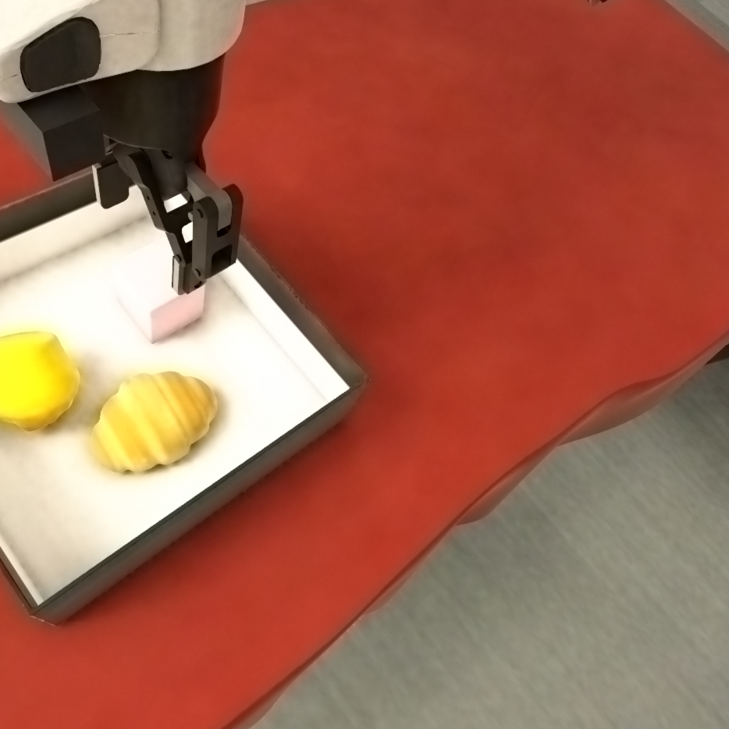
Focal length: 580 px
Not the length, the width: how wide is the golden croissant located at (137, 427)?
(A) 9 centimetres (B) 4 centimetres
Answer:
(A) 9 centimetres
